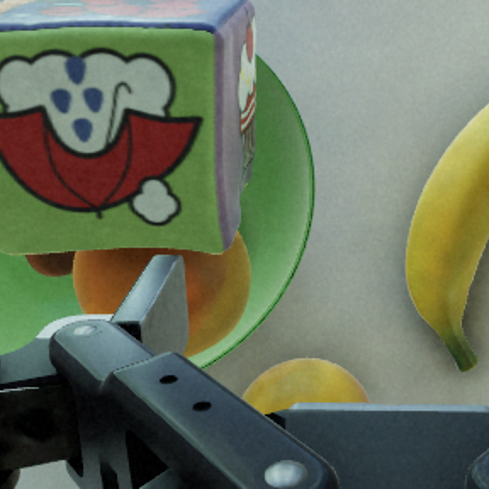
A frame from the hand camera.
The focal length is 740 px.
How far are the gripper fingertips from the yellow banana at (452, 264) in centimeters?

15 centimetres.

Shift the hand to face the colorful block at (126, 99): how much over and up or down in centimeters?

7 centimetres left / 3 centimetres up.

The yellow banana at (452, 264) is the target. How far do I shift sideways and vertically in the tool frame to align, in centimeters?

4 centimetres right / 5 centimetres down.

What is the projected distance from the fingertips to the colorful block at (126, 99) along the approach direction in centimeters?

5 centimetres.

